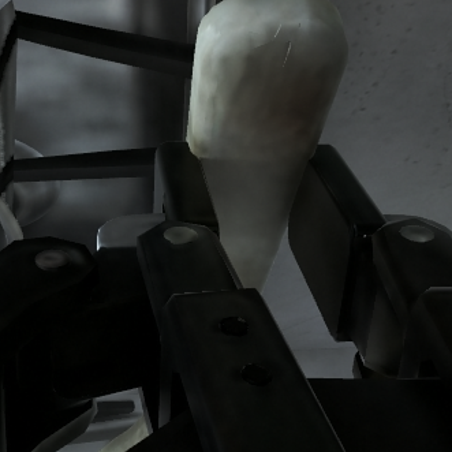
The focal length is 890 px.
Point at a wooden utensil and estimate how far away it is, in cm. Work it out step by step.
Position in the image: (264, 123)
Edges: (190, 107), (313, 153)
Span in pixels = sqrt((313 - 190)^2 + (153 - 107)^2) = 131 px
Physical span ≈ 2.4 cm
Distance from the camera = focal length * physical span / span in pixels = 890 * 2.4 / 131 = 16.3 cm
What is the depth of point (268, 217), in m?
0.177
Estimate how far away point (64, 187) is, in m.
0.539
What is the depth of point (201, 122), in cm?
15.0
